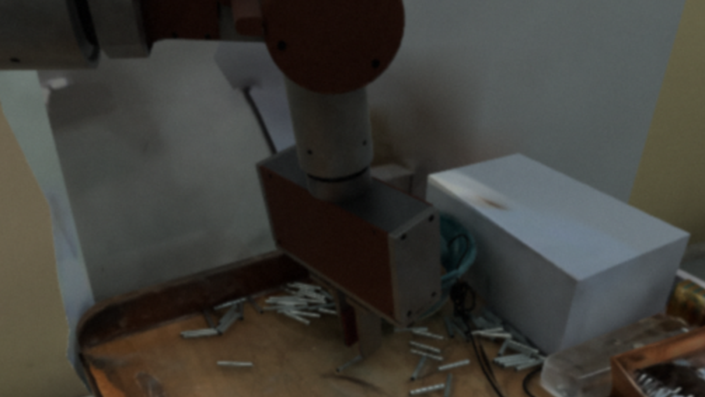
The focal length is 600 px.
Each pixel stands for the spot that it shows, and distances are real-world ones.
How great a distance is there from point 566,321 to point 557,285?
3.3 centimetres

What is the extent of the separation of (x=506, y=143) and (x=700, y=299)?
1.210ft

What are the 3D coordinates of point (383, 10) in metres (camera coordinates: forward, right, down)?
(0.281, 0.016, -0.084)

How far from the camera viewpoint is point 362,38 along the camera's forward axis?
0.29 m

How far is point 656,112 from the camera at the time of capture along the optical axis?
1859mm

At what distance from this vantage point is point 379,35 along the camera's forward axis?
28.6 centimetres

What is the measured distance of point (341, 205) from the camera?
411 millimetres

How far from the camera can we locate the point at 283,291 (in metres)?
0.63

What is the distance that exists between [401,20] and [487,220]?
34.4cm

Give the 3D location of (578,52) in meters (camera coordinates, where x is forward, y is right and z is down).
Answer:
(0.843, 0.321, -0.201)

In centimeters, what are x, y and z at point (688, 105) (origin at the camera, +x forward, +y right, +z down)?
(190.2, 109.2, -29.3)

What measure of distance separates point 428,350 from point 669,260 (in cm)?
25.3

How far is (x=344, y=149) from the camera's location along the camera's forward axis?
392 millimetres

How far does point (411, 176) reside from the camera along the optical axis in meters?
0.76

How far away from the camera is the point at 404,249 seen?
385mm

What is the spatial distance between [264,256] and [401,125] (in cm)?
23.5

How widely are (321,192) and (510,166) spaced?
0.36m

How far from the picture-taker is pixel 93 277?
1.846 feet
